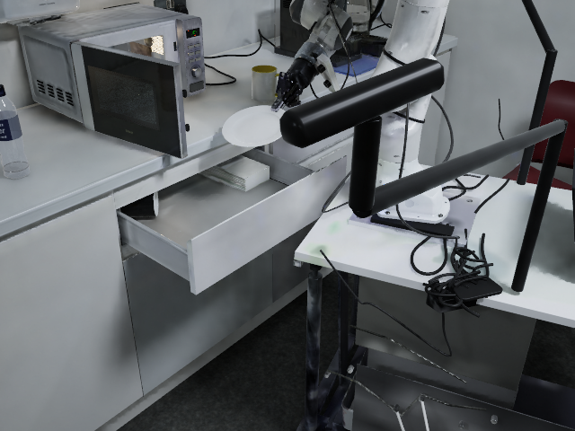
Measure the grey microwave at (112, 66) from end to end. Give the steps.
Physical size ~ 54.7 cm
Opposite edges: (20, 42), (203, 91)
Size in pixels = sqrt((203 - 20)**2 + (91 - 42)**2) = 189 px
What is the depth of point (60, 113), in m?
1.801
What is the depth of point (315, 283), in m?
1.525
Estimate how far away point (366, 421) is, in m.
1.613
